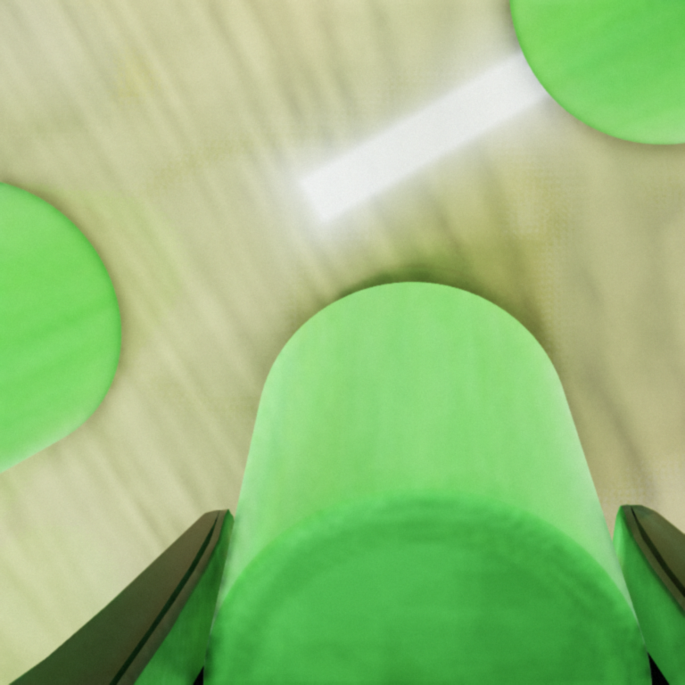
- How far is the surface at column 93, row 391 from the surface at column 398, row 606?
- roughly 11.0 cm
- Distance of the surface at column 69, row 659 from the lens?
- roughly 6.7 cm
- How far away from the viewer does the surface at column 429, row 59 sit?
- roughly 15.6 cm
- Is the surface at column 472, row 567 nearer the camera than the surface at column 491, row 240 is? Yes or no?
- yes
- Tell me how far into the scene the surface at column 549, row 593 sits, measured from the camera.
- roughly 7.4 cm
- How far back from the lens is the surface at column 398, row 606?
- roughly 7.5 cm
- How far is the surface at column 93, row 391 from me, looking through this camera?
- roughly 16.8 cm
